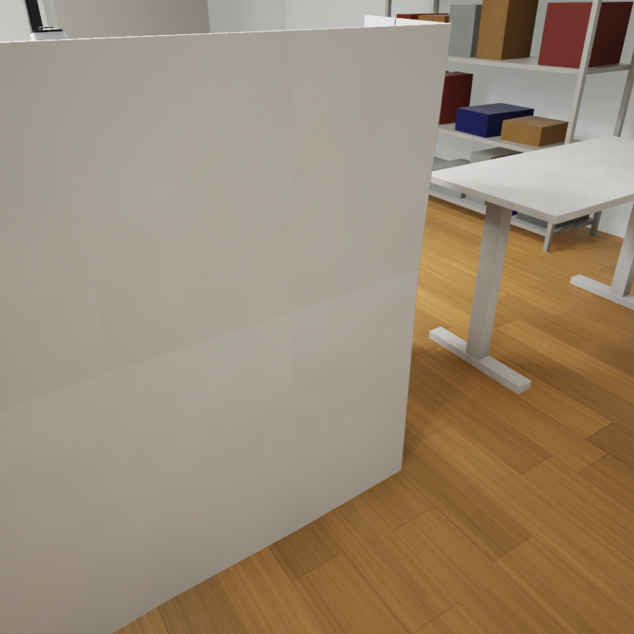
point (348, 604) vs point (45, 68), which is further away I think point (348, 604).
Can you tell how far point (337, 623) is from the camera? Around 137 centimetres.
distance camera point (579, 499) 170 centimetres or so.
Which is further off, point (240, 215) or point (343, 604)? Point (343, 604) sits farther back.
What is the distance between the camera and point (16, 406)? Around 99 centimetres.
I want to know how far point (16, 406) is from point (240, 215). Estimated: 53 centimetres.
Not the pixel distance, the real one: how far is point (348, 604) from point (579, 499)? approx 79 centimetres
